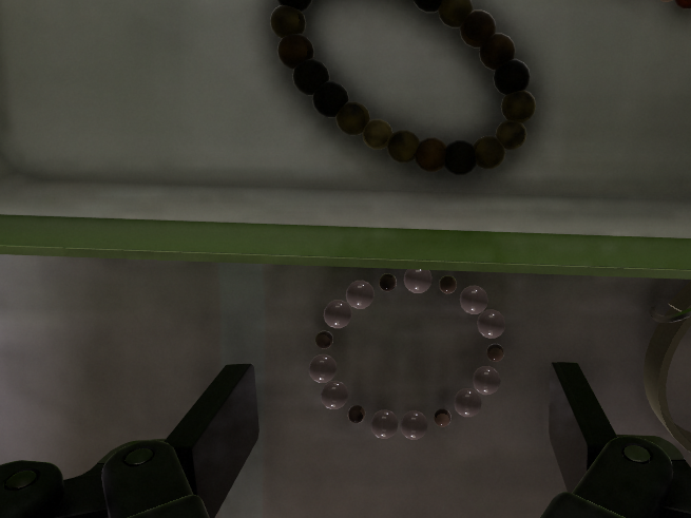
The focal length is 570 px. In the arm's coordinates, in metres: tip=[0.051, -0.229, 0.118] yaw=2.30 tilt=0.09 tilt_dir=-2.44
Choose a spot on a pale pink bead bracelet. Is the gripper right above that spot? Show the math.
Pale pink bead bracelet: at (475, 305)
Where the gripper would land: (408, 353)
Offset right in the picture ≈ 0.021 m
Offset up in the picture ≈ 0.017 m
Picture right, in the arm's axes = (cos(yaw), sin(yaw)) = (cos(2.30), sin(2.30)) = (-0.666, 0.746)
Picture up, in the arm's axes = (-sin(yaw), cos(yaw)) = (-0.746, -0.666)
Move = offset right × picture right + offset up × picture up = 0.021 × (-0.666, 0.746) + 0.017 × (-0.746, -0.666) = (-0.027, 0.004) m
Goal = tip + move = (0.051, -0.229) + (-0.027, 0.004) = (0.024, -0.225) m
Distance to move = √((-0.027)² + 0.004²) = 0.027 m
Lined up (within 0.02 m)? 0.027 ≥ 0.02, so no
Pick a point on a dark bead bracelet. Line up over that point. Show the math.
Dark bead bracelet: at (291, 55)
Where the gripper would land: (408, 353)
Offset right in the picture ≈ -0.031 m
Offset up in the picture ≈ 0.090 m
Picture right, in the arm's axes = (cos(yaw), sin(yaw)) = (cos(2.30), sin(2.30)) = (-0.666, 0.746)
Picture up, in the arm's axes = (-sin(yaw), cos(yaw)) = (-0.746, -0.666)
Move = offset right × picture right + offset up × picture up = -0.031 × (-0.666, 0.746) + 0.090 × (-0.746, -0.666) = (-0.046, -0.083) m
Goal = tip + move = (0.051, -0.229) + (-0.046, -0.083) = (0.005, -0.312) m
Distance to move = √((-0.046)² + (-0.083)²) = 0.095 m
Lined up before moving (within 0.02 m)? 0.095 ≥ 0.02, so no
